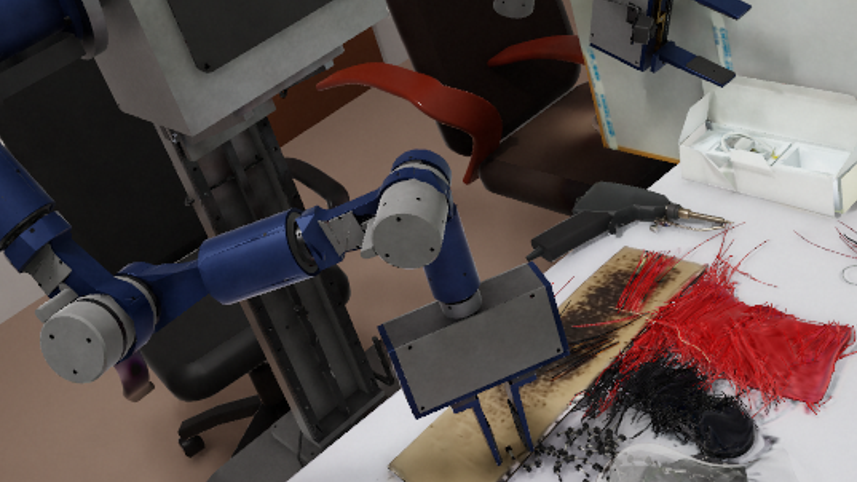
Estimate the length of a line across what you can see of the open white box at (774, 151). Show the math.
True size ≈ 13.7 cm
Edge pixels: (763, 197), (792, 84)
Size in pixels = sqrt((792 - 763)^2 + (197 - 84)^2) = 117 px
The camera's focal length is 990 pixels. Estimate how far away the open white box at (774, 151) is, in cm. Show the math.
Distance from the camera = focal length * true size / size in pixels = 990 * 13.7 / 117 = 115.9 cm
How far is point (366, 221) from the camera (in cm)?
80.0
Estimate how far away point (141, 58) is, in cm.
100.4
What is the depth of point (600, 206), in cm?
123.9
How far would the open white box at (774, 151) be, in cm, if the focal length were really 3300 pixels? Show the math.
Distance from the camera = focal length * true size / size in pixels = 3300 * 13.7 / 117 = 386.4 cm
